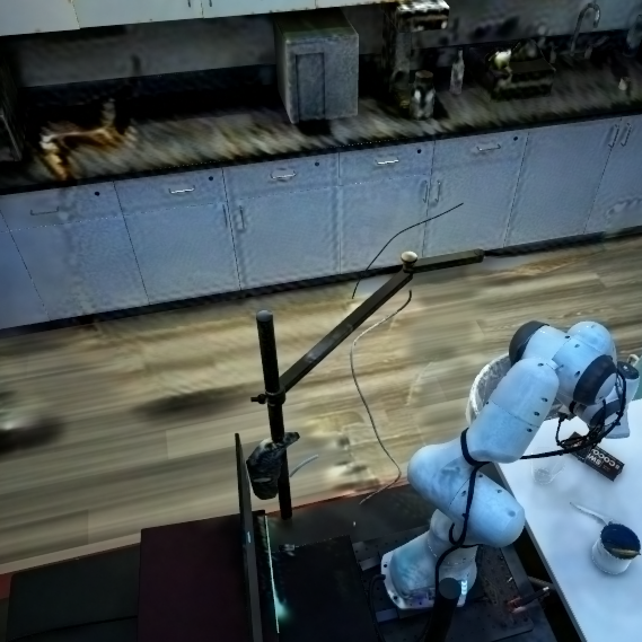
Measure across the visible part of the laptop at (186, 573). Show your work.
Real size ≈ 29.3 cm
Edges: (138, 578), (271, 567)
Apparent size = √((271 − 138)² + (578 − 567)²) = 133 px
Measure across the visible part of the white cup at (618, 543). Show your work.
Real size ≈ 12.3 cm
Edges: (599, 566), (630, 529)
Apparent size = √((630 − 599)² + (566 − 529)²) = 48 px
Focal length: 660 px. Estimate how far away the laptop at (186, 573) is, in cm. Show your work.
Distance from the camera = focal length × real size ÷ apparent size = 660 × 29.3 ÷ 133 = 145.4 cm
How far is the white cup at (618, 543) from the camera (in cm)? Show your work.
Distance from the camera = focal length × real size ÷ apparent size = 660 × 12.3 ÷ 48 = 169.1 cm
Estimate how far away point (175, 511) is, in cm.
254.0
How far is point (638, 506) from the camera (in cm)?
178.5
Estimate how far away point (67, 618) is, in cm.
150.5
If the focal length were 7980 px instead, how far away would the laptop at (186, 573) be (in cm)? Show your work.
Distance from the camera = focal length × real size ÷ apparent size = 7980 × 29.3 ÷ 133 = 1758.0 cm
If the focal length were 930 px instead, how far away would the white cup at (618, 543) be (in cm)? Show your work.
Distance from the camera = focal length × real size ÷ apparent size = 930 × 12.3 ÷ 48 = 238.3 cm
